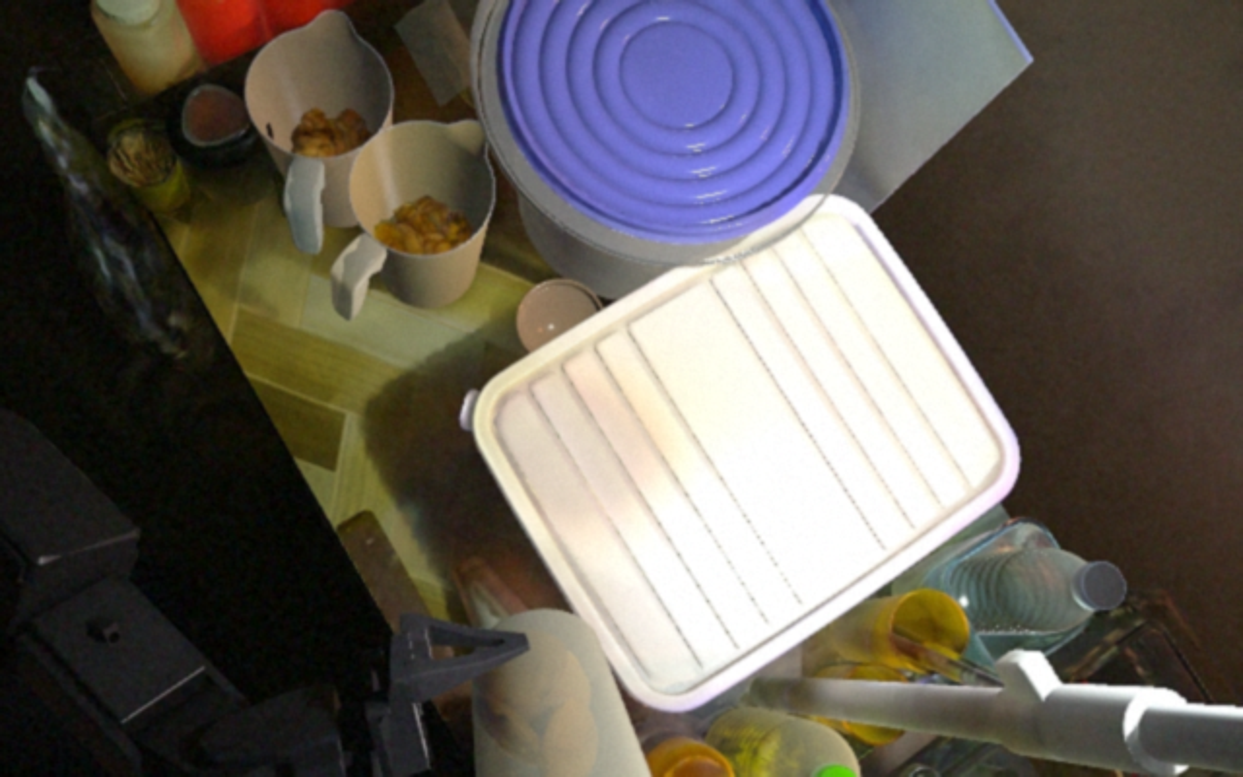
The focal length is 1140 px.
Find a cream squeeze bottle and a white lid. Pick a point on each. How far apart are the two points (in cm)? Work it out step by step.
Cream squeeze bottle: at (171, 63), depth: about 89.2 cm
White lid: at (838, 393), depth: about 90.3 cm
Offset across the image: about 58.6 cm
Depth offset = 90.3 - 89.2 = 1.1 cm
Total distance = sqrt(offset across the image^2 + depth offset^2) = sqrt(58.6^2 + 1.1^2) = 58.6 cm
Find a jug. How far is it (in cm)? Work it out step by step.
Position in the image: (436, 282)
Opposite edges: (351, 208), (485, 235)
Apparent size = sqrt((485 - 351)^2 + (235 - 208)^2) = 137 px
Physical size: about 10.8 cm
Depth = focal length * physical size / apparent size = 1140 * 10.8 / 137 = 89.9 cm
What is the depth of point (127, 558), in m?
0.777
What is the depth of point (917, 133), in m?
0.854
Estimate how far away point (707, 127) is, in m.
0.817
